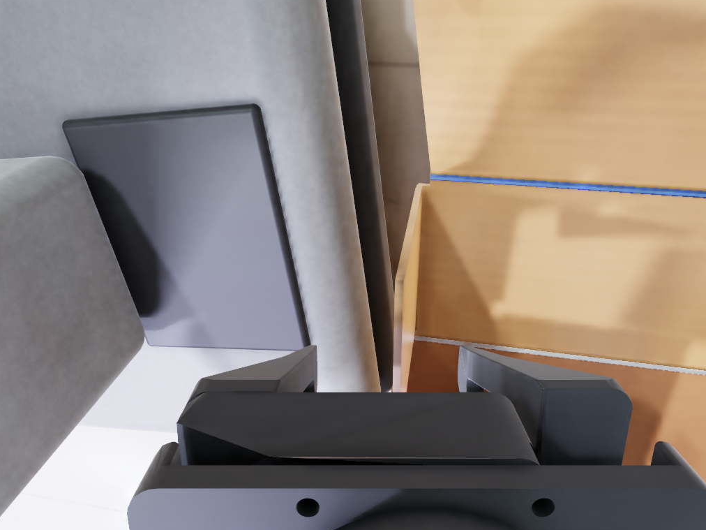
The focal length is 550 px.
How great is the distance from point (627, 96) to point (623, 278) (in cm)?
8.3

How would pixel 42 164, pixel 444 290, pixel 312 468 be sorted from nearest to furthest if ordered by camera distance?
pixel 312 468
pixel 444 290
pixel 42 164

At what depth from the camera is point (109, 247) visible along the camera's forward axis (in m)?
0.401

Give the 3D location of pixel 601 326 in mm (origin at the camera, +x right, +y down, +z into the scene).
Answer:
(118, 29, 261)

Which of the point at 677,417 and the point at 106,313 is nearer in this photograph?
the point at 677,417

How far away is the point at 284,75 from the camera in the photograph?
0.346 metres

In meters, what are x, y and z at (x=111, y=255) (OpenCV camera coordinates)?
(-0.176, -0.007, 0.403)

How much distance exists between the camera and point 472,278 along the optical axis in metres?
0.263

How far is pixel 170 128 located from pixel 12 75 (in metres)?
0.120

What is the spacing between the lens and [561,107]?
0.697 ft

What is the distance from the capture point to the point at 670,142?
212 mm

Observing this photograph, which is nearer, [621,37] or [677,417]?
[621,37]

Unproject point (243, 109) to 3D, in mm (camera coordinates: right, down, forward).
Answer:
(-70, -99, 351)

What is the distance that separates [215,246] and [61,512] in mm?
923

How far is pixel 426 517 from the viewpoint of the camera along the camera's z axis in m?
0.092

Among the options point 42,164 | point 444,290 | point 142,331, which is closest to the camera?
point 444,290

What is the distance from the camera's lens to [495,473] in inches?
3.77

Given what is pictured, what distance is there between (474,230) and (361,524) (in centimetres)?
17.7

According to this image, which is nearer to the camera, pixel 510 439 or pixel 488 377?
pixel 510 439

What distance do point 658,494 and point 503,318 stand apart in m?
0.180

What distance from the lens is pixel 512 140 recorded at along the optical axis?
22.5cm

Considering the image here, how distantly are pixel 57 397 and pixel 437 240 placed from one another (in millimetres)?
264

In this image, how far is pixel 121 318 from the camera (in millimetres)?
411
